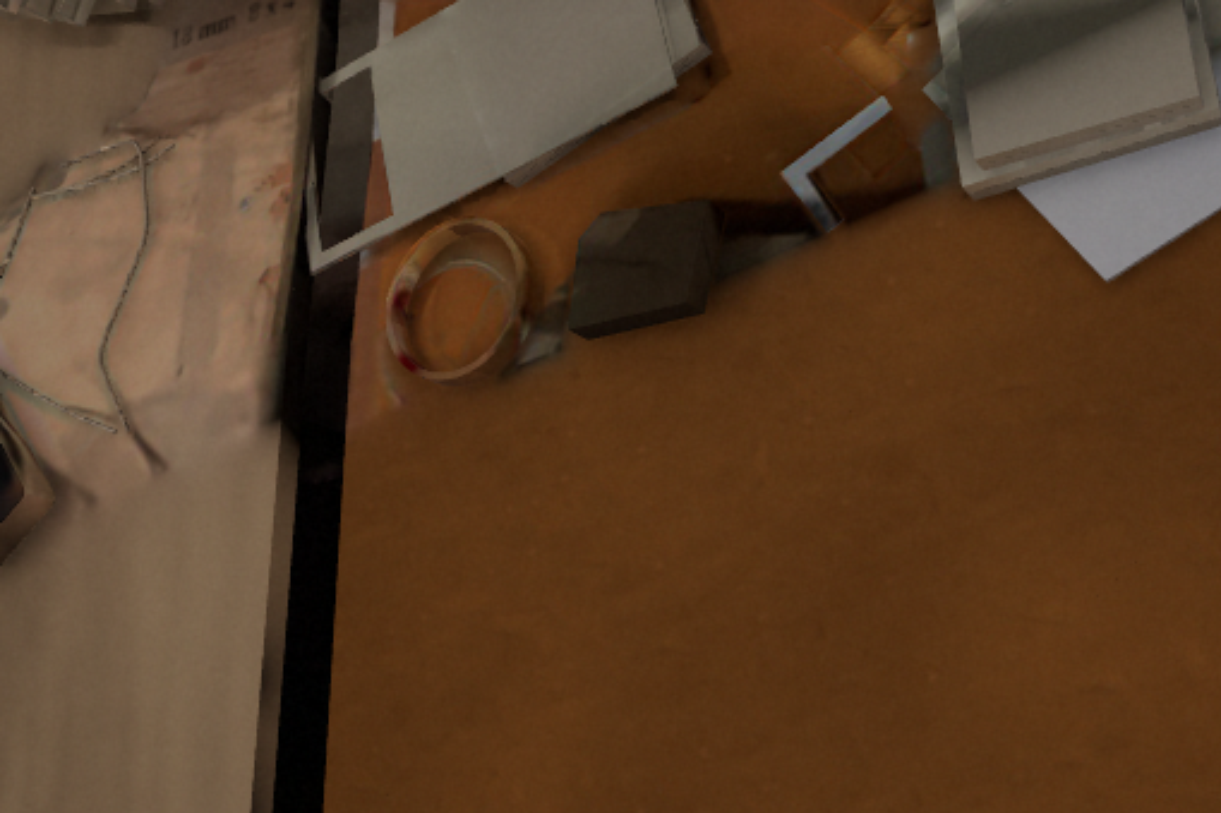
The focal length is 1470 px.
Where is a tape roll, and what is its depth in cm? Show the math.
Location: (413, 265)
Opposite edges: (417, 376), (505, 228)
Size in pixels = √((505 - 417)² + (376 - 228)²) = 172 px
Actual size ≈ 9.0 cm
Distance = focal length × actual size / size in pixels = 1470 × 9.0 / 172 = 76.9 cm
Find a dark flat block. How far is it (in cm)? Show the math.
Location: (632, 284)
Opposite edges: (573, 278), (714, 261)
Size in pixels = √((714 - 573)² + (278 - 261)²) = 142 px
Actual size ≈ 7.3 cm
Distance = focal length × actual size / size in pixels = 1470 × 7.3 / 142 = 75.6 cm
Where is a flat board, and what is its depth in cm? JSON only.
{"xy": [478, 85], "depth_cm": 79.9}
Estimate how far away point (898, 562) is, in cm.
64.0
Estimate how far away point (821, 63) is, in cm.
71.8
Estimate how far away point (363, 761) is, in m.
0.744
